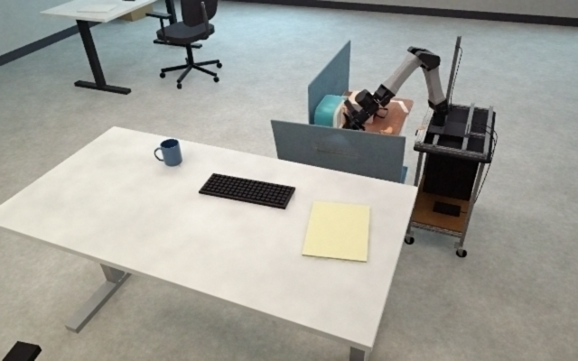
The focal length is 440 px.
What distance separates the mug at (171, 160) from the camera?
It's roughly 1.88 m from the lens.
I want to know how far the computer keyboard at (266, 192) is from the camera.
The depth is 1.70 m.
Camera distance of the spot at pixel (432, 148)?
2.09 m.
From this vantage point, how far off is the spot at pixel (187, 328)?
Roughly 2.09 m.
What's the camera's distance to the spot at pixel (517, 240)?
Close to 2.47 m.
Could you estimate how far the spot at pixel (41, 234) is from the camera?
1.58 m or so.
How far is the spot at pixel (419, 339) from where the picture was taken?
The spot at pixel (419, 339) sits about 1.99 m away.
